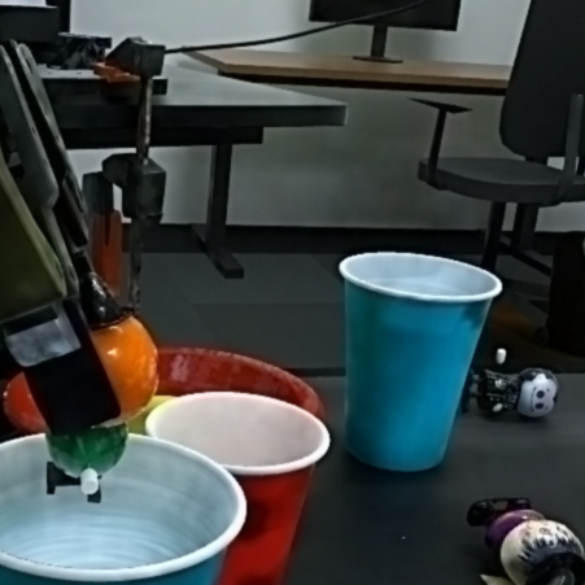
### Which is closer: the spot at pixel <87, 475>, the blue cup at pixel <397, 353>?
The spot at pixel <87, 475>

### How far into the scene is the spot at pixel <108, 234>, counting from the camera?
0.832 m

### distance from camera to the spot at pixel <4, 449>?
0.351 m

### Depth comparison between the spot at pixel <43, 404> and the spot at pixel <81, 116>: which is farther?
The spot at pixel <81, 116>

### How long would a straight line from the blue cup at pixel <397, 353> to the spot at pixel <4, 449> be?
0.301 m

